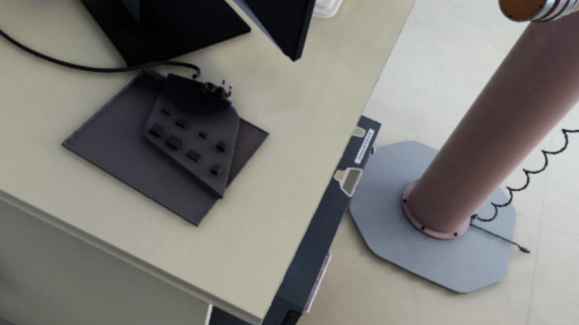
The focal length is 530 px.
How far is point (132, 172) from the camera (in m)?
0.622
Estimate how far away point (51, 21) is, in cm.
75.1
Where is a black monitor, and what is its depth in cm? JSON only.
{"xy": [173, 31], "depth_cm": 75.6}
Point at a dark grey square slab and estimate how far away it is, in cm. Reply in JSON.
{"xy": [110, 147], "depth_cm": 63.7}
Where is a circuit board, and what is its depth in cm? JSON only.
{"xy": [194, 126], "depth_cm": 66.2}
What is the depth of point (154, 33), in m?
0.748
